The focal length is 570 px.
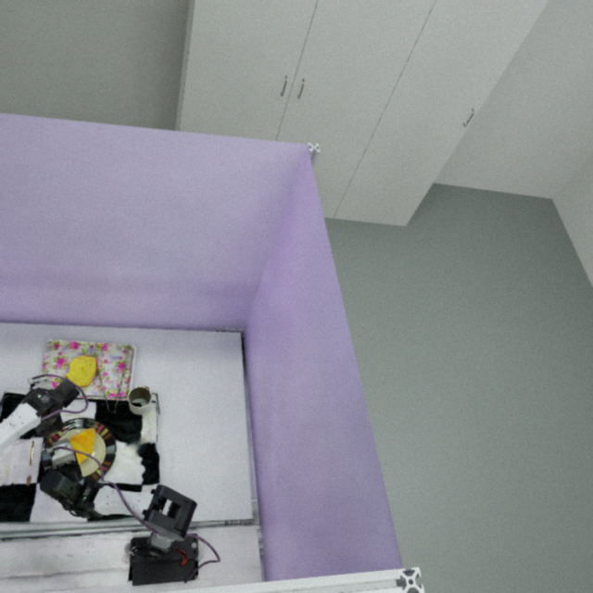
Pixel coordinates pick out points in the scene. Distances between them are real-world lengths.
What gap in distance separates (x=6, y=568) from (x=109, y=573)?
28.1 cm

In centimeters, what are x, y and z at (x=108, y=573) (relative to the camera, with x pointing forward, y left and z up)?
(166.4, 55.1, -81.2)

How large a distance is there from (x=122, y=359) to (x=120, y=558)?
0.662 meters

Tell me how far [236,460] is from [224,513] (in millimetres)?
182

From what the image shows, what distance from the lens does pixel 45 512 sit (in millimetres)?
1700

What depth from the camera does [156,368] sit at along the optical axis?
6.766 feet

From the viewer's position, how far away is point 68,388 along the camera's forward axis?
158.5 cm

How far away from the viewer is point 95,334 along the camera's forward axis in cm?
207.5

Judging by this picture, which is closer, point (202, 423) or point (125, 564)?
point (125, 564)

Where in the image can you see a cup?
(145, 390)

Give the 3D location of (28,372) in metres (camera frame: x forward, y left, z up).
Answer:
(1.934, 0.915, -0.258)

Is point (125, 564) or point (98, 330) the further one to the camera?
point (98, 330)

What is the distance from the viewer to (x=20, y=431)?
1.445m

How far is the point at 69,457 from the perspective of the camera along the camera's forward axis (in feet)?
5.101

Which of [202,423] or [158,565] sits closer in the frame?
[158,565]

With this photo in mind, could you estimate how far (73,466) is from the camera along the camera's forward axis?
1587mm

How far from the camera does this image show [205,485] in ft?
6.160

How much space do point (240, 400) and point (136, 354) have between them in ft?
1.363

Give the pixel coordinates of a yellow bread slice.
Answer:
(80, 375)
